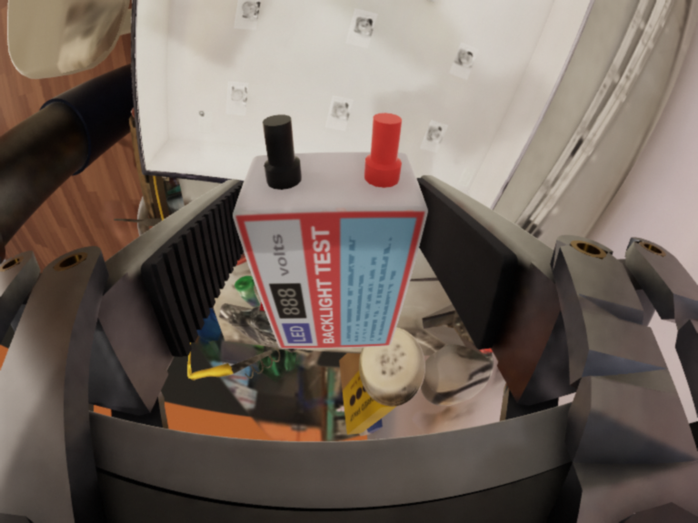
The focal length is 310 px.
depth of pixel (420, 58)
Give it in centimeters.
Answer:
30.5 centimeters from the camera.
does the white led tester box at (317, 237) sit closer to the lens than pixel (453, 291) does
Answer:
no
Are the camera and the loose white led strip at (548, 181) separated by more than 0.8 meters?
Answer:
no
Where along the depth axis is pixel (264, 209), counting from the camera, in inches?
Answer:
Somewhere near 3.3 inches.
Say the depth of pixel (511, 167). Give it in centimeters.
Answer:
38.8 centimeters or so.
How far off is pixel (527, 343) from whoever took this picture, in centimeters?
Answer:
4.3 centimeters, roughly.
